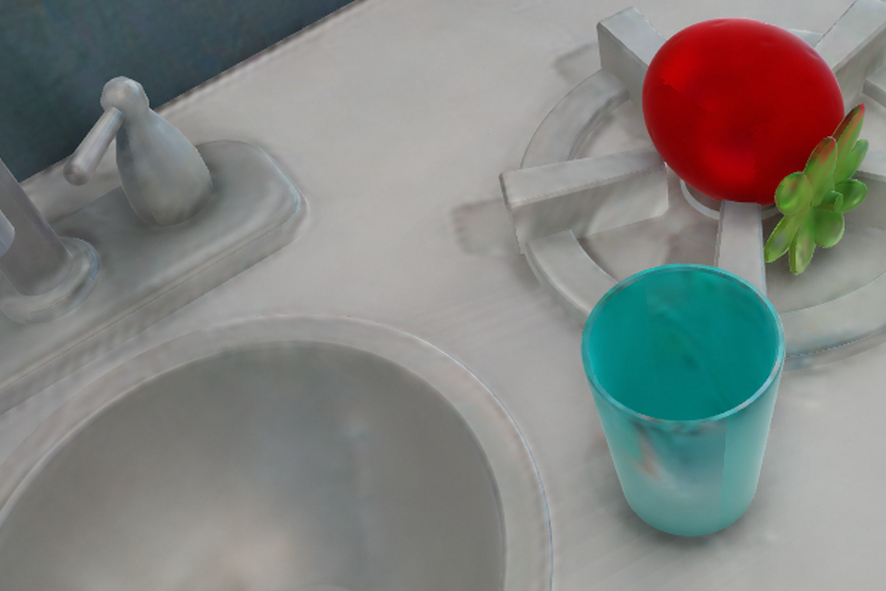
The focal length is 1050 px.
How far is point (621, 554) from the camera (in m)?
0.245
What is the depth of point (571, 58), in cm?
35.6
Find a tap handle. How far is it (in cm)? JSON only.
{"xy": [181, 180], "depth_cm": 31.8}
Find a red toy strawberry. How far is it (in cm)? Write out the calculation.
Location: (773, 99)
Endpoints: (670, 37), (848, 212)
Span in the image = sqrt((848 - 670)^2 + (212 - 37)^2) = 250 px
Real span: about 6.6 cm
Depth = focal length * real span / span in the image = 1050 * 6.6 / 250 = 27.7 cm
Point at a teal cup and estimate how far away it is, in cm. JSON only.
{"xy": [688, 350], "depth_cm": 24.1}
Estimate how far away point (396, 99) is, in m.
0.359
